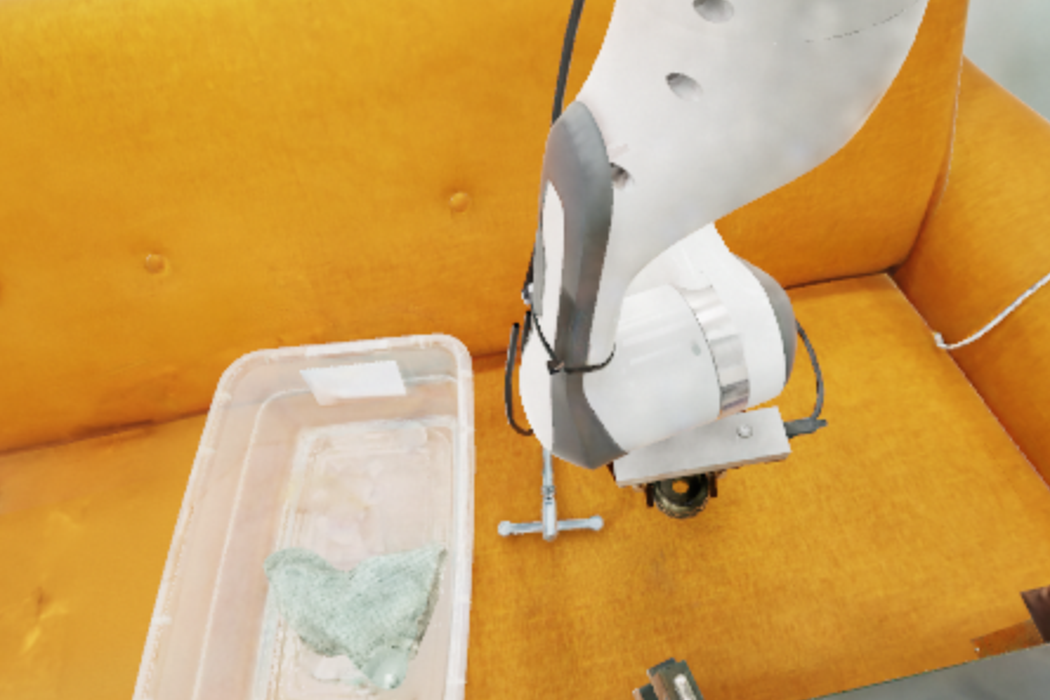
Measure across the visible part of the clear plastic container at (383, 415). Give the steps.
True span: about 28.4 cm
Edges: (167, 555), (471, 555)
Span in pixels = 471 - 167 = 304 px
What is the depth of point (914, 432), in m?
0.778
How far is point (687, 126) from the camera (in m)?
0.253
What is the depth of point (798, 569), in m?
0.709
